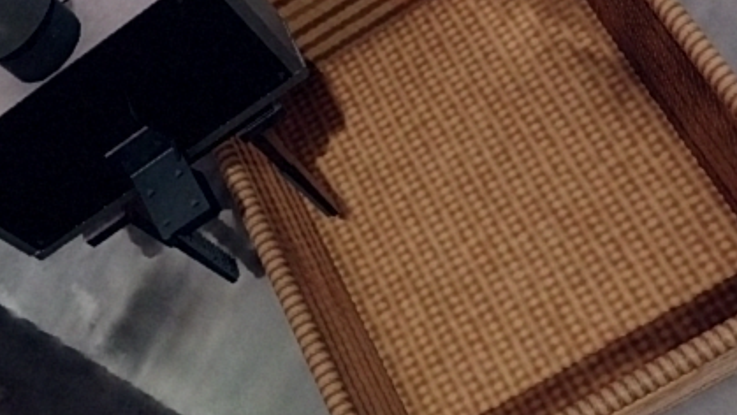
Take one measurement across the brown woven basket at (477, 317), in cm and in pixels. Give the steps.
Physical size ≈ 24.8 cm
Edge pixels: (278, 299), (703, 32)
Size in the image = √((703 − 278)² + (299 − 32)²) = 502 px
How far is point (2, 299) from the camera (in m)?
0.720
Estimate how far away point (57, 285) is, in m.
0.709
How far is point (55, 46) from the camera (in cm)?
40.2
